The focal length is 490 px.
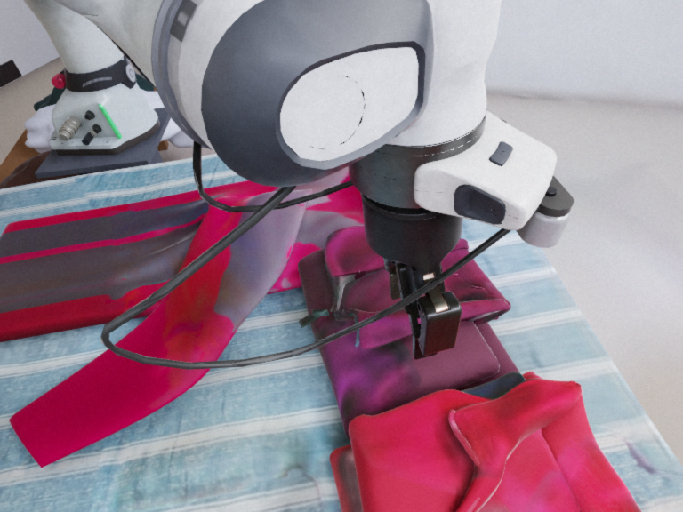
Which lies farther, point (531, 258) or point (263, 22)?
point (531, 258)

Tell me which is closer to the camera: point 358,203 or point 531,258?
point 531,258

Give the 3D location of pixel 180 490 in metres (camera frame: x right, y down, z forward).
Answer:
(-0.166, 0.243, 0.511)

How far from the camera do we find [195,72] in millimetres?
198

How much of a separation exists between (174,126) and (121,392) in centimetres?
111.5

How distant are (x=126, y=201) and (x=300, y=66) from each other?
0.81 m

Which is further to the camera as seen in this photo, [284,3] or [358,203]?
[358,203]

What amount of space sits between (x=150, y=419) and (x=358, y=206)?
41.6 centimetres

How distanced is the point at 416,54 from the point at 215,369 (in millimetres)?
498

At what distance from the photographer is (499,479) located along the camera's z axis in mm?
362

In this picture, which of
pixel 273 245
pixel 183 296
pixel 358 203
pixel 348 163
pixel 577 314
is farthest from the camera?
pixel 358 203

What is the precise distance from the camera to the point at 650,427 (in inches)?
19.53

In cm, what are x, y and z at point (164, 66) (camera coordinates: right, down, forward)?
(-7.9, -8.5, 22.1)

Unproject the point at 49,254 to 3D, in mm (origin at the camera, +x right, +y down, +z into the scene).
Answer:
(-454, -2, 766)

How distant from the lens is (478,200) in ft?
0.94

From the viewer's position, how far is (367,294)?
0.58 metres

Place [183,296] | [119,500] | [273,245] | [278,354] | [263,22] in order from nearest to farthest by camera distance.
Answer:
[263,22] → [278,354] → [119,500] → [183,296] → [273,245]

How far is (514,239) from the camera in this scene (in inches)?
28.03

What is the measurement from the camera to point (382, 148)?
11.15 inches

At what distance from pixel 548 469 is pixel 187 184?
2.477ft

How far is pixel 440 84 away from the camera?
0.25 metres

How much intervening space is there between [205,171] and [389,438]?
679mm

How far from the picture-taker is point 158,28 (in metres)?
0.22
